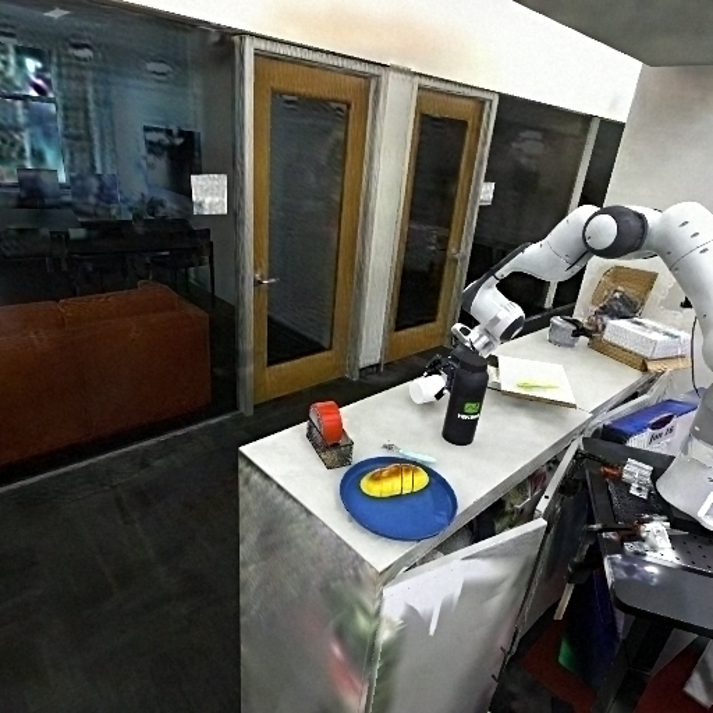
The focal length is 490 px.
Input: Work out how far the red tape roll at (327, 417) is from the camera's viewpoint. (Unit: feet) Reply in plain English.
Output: The scene depth at the red tape roll at (327, 417) is 3.7 feet.
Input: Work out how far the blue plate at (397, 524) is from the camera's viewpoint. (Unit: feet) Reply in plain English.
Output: The scene depth at the blue plate at (397, 524) is 3.2 feet.
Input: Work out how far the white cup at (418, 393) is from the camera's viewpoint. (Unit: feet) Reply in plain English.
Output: The scene depth at the white cup at (418, 393) is 4.5 feet.
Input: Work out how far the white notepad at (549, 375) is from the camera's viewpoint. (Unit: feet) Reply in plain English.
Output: The scene depth at the white notepad at (549, 375) is 5.3 feet.
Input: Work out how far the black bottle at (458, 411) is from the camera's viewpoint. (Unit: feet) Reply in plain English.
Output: The scene depth at the black bottle at (458, 411) is 4.0 feet.
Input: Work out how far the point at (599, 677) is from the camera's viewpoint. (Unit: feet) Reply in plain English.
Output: The scene depth at the point at (599, 677) is 5.7 feet.
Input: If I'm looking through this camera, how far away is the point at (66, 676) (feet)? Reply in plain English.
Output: The distance from the camera to the point at (66, 676) comes out to 5.5 feet.
